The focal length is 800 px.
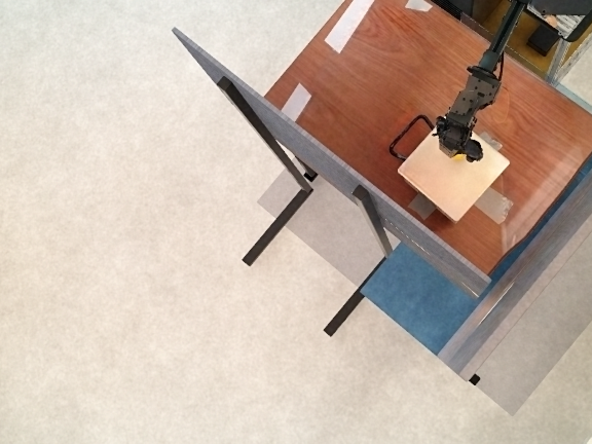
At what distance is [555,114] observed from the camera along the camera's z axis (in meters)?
1.519

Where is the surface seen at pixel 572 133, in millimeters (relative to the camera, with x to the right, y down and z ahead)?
(525, -169, 1508)

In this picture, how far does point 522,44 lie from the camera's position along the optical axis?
6.703ft

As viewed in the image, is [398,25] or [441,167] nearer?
[441,167]

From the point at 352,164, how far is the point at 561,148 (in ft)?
1.310

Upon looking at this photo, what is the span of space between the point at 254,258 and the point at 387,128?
0.769 metres

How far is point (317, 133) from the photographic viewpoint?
1594mm

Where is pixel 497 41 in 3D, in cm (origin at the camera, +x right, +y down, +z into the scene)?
(31.3, -27.9, 123.3)

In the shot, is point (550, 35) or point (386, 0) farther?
point (550, 35)

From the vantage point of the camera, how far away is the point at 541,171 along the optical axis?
150.7cm

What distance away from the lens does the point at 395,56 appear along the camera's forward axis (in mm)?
1592

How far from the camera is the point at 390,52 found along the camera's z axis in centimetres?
159.4

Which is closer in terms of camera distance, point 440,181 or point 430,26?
point 440,181

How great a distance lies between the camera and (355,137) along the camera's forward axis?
157.9 centimetres

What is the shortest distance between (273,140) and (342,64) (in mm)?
225

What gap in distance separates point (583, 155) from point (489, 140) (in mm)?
175

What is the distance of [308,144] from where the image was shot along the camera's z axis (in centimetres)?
132.7
